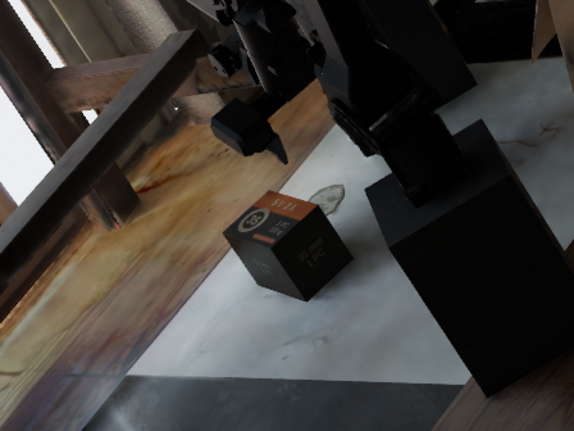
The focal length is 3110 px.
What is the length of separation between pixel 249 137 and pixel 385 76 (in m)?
0.220

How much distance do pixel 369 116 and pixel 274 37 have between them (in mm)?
173

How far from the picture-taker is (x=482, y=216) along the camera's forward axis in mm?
3044

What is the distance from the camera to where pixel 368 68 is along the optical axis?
3.021m

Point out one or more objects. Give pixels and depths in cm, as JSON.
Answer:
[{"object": "small product box", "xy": [276, 259], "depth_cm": 347.0}]

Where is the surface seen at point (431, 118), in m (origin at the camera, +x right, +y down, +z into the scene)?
(0.142, -0.095, 3.051)

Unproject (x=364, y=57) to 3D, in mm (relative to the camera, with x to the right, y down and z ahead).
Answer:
(75, -154, 3014)

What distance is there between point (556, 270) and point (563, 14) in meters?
0.413

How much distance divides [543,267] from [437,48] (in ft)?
2.102

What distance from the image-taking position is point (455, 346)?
10.174 feet

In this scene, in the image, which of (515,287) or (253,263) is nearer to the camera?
(515,287)

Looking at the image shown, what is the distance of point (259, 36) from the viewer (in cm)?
315.5

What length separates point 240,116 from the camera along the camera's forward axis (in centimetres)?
321.4

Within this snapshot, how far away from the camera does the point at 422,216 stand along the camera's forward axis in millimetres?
3058

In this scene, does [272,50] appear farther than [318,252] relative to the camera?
No

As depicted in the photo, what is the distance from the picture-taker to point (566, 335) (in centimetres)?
311.5

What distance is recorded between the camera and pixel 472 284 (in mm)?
3074
